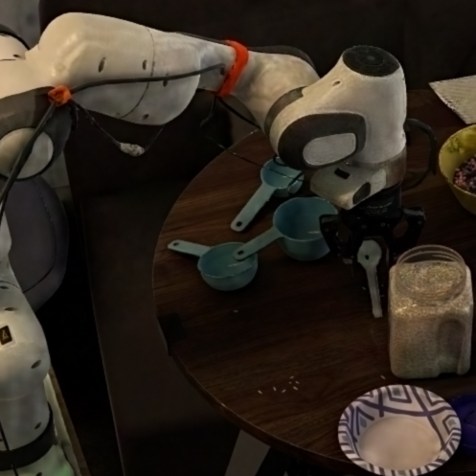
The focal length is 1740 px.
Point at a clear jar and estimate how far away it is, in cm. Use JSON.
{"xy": [422, 326], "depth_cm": 215.4}
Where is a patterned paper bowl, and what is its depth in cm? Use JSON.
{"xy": [397, 425], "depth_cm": 216.7}
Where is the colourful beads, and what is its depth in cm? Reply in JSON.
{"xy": [472, 168], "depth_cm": 248.0}
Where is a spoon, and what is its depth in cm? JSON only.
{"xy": [371, 273], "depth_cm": 236.3}
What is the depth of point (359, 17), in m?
3.469
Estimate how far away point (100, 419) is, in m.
3.681
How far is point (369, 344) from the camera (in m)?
2.276
